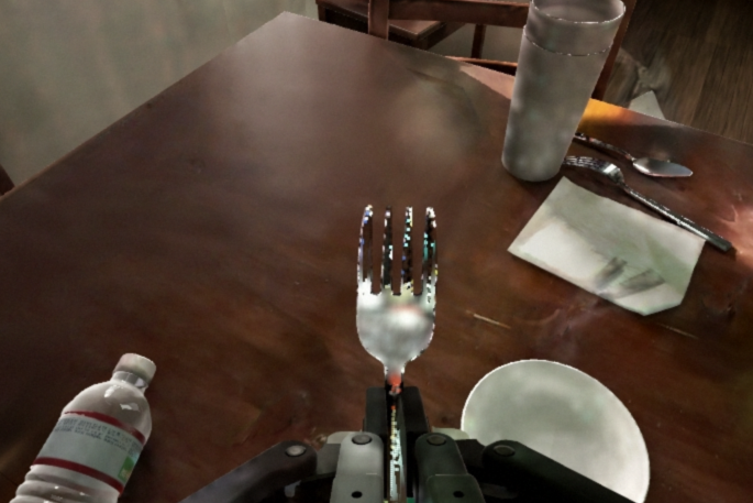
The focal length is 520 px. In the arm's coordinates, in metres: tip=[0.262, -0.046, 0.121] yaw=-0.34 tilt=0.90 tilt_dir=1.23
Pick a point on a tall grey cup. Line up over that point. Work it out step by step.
Tall grey cup: pixel (567, 87)
Spot straight below the gripper: below the picture
Gap right in the picture ≈ 0.193 m
Gap up in the picture ≈ 0.393 m
Picture right, in the arm's axes = (cos(yaw), sin(yaw)) = (cos(-0.34), sin(-0.34)) = (0.943, -0.333)
Picture up, in the arm's axes = (-sin(yaw), cos(yaw)) = (0.333, 0.943)
Move = gap right · picture right + gap up · picture up = 0.193 · (0.943, -0.333) + 0.393 · (0.333, 0.943) = (0.313, 0.306) m
Goal = tip + move = (0.262, -0.046) + (0.313, 0.306) = (0.575, 0.260) m
Length of the move = √(0.313² + 0.306²) = 0.438 m
Lined up already (within 0.02 m)? 0.438 ≥ 0.02, so no
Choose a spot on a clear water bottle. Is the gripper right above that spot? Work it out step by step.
Clear water bottle: pixel (109, 411)
Spot straight below the gripper: below the picture
Gap right in the picture ≈ -0.196 m
Gap up in the picture ≈ 0.081 m
Picture right, in the arm's axes = (cos(yaw), sin(yaw)) = (cos(-0.34), sin(-0.34)) = (0.943, -0.333)
Picture up, in the arm's axes = (-sin(yaw), cos(yaw)) = (0.333, 0.943)
Move = gap right · picture right + gap up · picture up = -0.196 · (0.943, -0.333) + 0.081 · (0.333, 0.943) = (-0.158, 0.142) m
Goal = tip + move = (0.262, -0.046) + (-0.158, 0.142) = (0.104, 0.096) m
Length of the move = √((-0.158)² + 0.142²) = 0.212 m
Lined up (within 0.02 m)? 0.212 ≥ 0.02, so no
